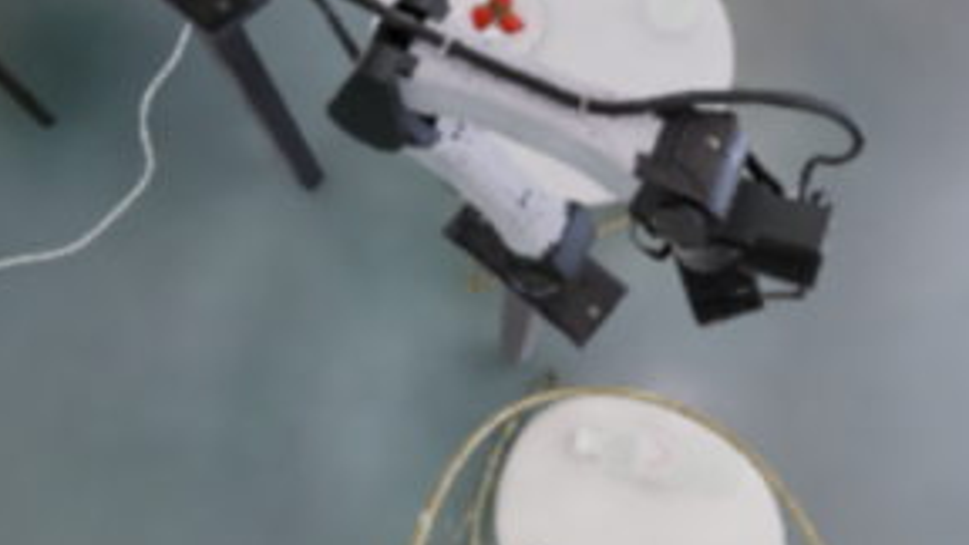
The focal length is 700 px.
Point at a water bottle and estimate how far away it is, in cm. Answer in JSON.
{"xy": [620, 455], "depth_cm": 94.2}
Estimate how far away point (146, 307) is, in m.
1.462
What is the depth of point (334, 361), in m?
1.469
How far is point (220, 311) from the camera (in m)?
1.476
